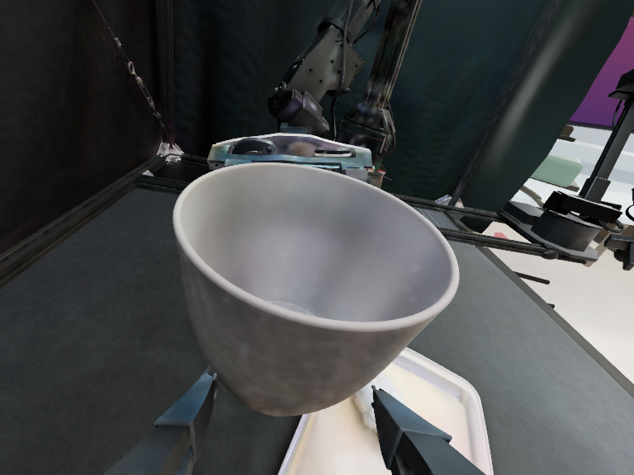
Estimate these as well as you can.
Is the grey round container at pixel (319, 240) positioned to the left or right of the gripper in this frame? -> Right
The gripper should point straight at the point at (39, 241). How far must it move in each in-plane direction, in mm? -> Left: 304 mm, then up: 32 mm
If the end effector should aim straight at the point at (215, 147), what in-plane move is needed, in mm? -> Left: 70 mm, then up: 131 mm
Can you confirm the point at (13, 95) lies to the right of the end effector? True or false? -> False
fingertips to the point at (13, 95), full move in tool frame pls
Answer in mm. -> Left: 306 mm, then up: 195 mm, then forward: 210 mm
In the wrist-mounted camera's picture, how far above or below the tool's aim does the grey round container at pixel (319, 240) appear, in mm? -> Up: 56 mm
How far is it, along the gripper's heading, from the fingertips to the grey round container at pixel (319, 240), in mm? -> 82 mm
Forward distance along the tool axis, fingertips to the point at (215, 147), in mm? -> 148 mm
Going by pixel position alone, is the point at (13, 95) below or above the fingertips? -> Above
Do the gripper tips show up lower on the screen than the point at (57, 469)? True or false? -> False
